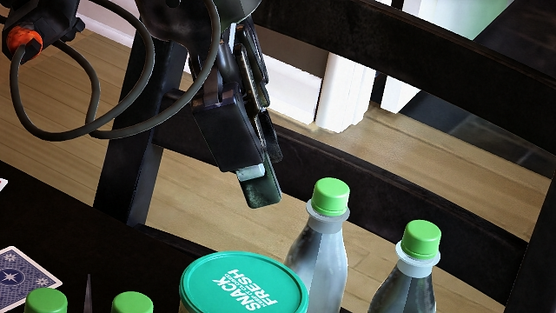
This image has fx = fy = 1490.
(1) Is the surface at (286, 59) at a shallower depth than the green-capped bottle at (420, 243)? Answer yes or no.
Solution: no
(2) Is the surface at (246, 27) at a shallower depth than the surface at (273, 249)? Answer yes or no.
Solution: yes
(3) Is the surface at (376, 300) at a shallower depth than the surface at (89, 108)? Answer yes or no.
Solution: no
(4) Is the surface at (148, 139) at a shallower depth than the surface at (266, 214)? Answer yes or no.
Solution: yes
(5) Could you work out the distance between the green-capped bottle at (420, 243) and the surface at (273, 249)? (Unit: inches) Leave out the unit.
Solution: 60.4
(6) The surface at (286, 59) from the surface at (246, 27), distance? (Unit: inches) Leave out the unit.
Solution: 78.7
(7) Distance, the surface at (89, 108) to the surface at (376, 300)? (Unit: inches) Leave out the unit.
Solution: 14.0
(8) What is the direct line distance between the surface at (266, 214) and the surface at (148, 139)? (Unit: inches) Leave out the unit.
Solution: 54.8
